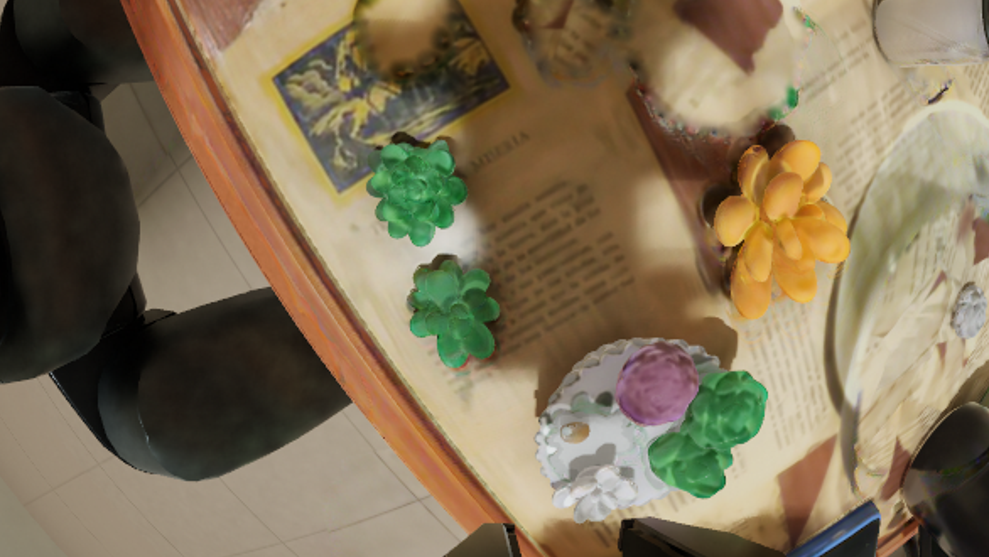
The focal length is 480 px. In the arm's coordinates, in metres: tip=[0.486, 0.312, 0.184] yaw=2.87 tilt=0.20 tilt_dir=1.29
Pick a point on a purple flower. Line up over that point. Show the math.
Purple flower: pixel (664, 387)
Spot straight below the gripper: (518, 309)
Error right in the picture ≈ 0.038 m
Error up in the picture ≈ -0.010 m
Picture right, in the arm's axes = (cos(yaw), sin(yaw)) = (cos(2.87), sin(2.87)) = (-0.963, 0.268)
Picture up, in the arm's axes = (-sin(yaw), cos(yaw)) = (-0.268, -0.963)
Move = error right × picture right + error up × picture up = 0.038 × (-0.963, 0.268) + (-0.010) × (-0.268, -0.963) = (-0.034, 0.020) m
Goal = tip + move = (0.486, 0.312) + (-0.034, 0.020) = (0.452, 0.332) m
Length of the move = √((-0.034)² + 0.020²) = 0.039 m
Already lined up (within 0.02 m)? 0.039 ≥ 0.02, so no
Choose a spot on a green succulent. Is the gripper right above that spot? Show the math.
Green succulent: pixel (407, 173)
Spot straight below the gripper: (518, 309)
Error right in the picture ≈ -0.031 m
Error up in the picture ≈ 0.045 m
Picture right, in the arm's axes = (cos(yaw), sin(yaw)) = (cos(2.87), sin(2.87)) = (-0.963, 0.268)
Picture up, in the arm's axes = (-sin(yaw), cos(yaw)) = (-0.268, -0.963)
Move = error right × picture right + error up × picture up = -0.031 × (-0.963, 0.268) + 0.045 × (-0.268, -0.963) = (0.018, -0.052) m
Goal = tip + move = (0.486, 0.312) + (0.018, -0.052) = (0.504, 0.260) m
Length of the move = √(0.018² + (-0.052)²) = 0.055 m
Lined up (within 0.02 m)? 0.055 ≥ 0.02, so no
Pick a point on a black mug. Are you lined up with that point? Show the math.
Black mug: pixel (942, 495)
Spot straight below the gripper: (518, 309)
Error right in the picture ≈ 0.230 m
Error up in the picture ≈ -0.106 m
Picture right, in the arm's axes = (cos(yaw), sin(yaw)) = (cos(2.87), sin(2.87)) = (-0.963, 0.268)
Picture up, in the arm's axes = (-sin(yaw), cos(yaw)) = (-0.268, -0.963)
Move = error right × picture right + error up × picture up = 0.230 × (-0.963, 0.268) + (-0.106) × (-0.268, -0.963) = (-0.193, 0.164) m
Goal = tip + move = (0.486, 0.312) + (-0.193, 0.164) = (0.293, 0.476) m
Length of the move = √((-0.193)² + 0.164²) = 0.253 m
Lined up (within 0.02 m)? 0.253 ≥ 0.02, so no
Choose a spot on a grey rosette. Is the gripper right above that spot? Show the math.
Grey rosette: pixel (967, 324)
Spot straight below the gripper: (518, 309)
Error right in the picture ≈ 0.225 m
Error up in the picture ≈ -0.017 m
Picture right, in the arm's axes = (cos(yaw), sin(yaw)) = (cos(2.87), sin(2.87)) = (-0.963, 0.268)
Picture up, in the arm's axes = (-sin(yaw), cos(yaw)) = (-0.268, -0.963)
Move = error right × picture right + error up × picture up = 0.225 × (-0.963, 0.268) + (-0.017) × (-0.268, -0.963) = (-0.212, 0.077) m
Goal = tip + move = (0.486, 0.312) + (-0.212, 0.077) = (0.274, 0.389) m
Length of the move = √((-0.212)² + 0.077²) = 0.226 m
Lined up (within 0.02 m)? 0.226 ≥ 0.02, so no
